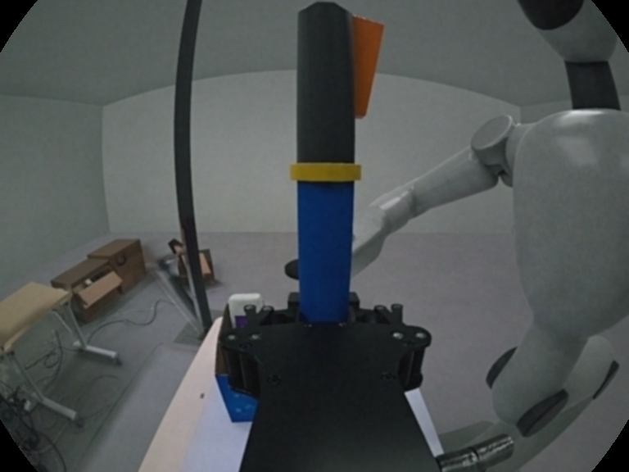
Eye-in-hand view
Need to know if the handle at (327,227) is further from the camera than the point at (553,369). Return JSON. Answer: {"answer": false}
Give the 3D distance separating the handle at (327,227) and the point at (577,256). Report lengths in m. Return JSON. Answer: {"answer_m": 0.268}
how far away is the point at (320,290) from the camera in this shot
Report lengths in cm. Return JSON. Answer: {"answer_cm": 13.0}
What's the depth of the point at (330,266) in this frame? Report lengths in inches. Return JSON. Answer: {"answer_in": 5.0}
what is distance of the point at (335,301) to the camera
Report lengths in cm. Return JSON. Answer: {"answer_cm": 13.2}
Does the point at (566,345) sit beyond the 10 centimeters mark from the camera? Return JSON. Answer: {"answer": true}
